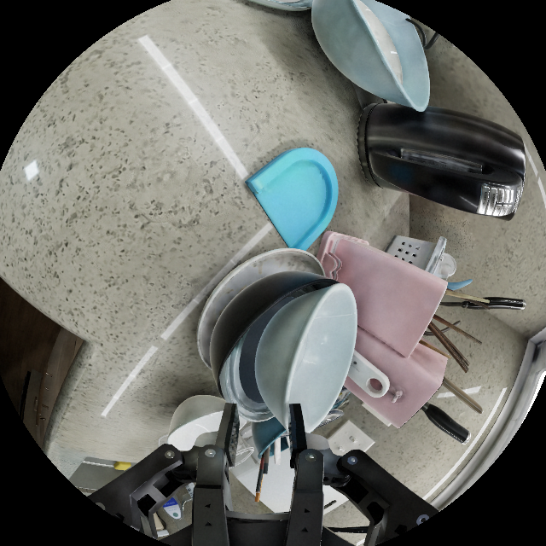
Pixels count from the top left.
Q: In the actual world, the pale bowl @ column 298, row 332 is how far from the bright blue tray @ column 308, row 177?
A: approximately 16.8 cm
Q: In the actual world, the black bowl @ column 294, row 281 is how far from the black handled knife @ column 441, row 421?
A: approximately 31.7 cm
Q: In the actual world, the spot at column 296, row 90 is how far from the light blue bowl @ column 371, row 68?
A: approximately 8.3 cm
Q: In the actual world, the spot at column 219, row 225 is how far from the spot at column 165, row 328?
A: approximately 11.9 cm
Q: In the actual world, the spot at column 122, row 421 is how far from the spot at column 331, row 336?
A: approximately 33.5 cm
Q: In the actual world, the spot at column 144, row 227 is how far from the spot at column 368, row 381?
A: approximately 30.2 cm
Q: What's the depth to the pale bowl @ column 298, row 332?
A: approximately 12.5 cm
